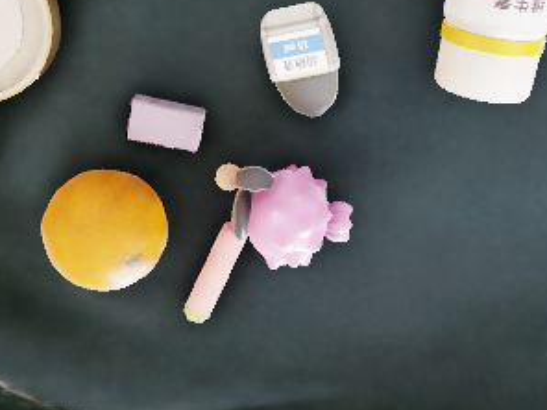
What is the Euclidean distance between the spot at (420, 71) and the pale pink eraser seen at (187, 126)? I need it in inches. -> 4.2 inches
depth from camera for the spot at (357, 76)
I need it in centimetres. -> 29.2 centimetres
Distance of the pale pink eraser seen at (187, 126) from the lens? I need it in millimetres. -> 296 millimetres
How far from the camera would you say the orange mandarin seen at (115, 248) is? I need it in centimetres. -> 28.7 centimetres
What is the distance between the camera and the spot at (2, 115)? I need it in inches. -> 12.1 inches
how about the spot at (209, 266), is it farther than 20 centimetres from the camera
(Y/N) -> Y
